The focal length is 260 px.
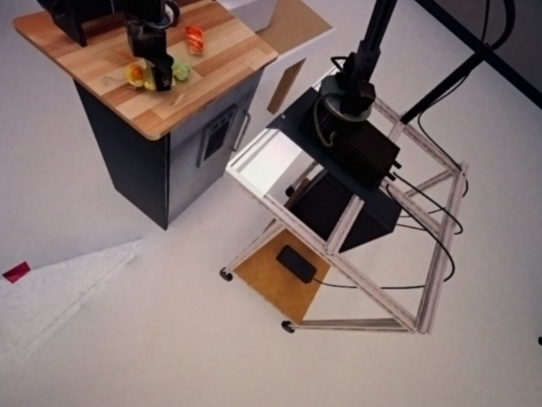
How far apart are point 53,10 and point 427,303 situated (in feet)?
2.48

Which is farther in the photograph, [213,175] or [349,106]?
[213,175]

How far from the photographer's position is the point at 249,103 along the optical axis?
736mm

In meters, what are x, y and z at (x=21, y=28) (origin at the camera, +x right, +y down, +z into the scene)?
(-0.394, -0.276, 0.401)

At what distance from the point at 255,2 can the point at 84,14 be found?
0.45 metres

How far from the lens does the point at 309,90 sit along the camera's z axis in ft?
1.87

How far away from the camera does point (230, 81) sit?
1.702 feet

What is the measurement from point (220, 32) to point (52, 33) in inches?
12.07

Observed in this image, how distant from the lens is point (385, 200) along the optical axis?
0.75 meters

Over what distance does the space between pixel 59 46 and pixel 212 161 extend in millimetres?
459

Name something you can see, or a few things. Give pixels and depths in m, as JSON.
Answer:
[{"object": "yellow plush toy", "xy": [137, 76], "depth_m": 0.394}]

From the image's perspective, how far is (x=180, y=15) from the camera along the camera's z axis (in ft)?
1.78

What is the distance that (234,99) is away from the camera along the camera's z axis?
24.55 inches

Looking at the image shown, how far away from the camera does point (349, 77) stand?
43.5cm

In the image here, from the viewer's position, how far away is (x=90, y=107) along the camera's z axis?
568mm

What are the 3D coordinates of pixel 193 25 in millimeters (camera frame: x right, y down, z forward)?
(-165, -381, 547)

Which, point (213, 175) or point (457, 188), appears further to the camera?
point (213, 175)

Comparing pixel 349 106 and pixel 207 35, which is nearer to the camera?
pixel 349 106
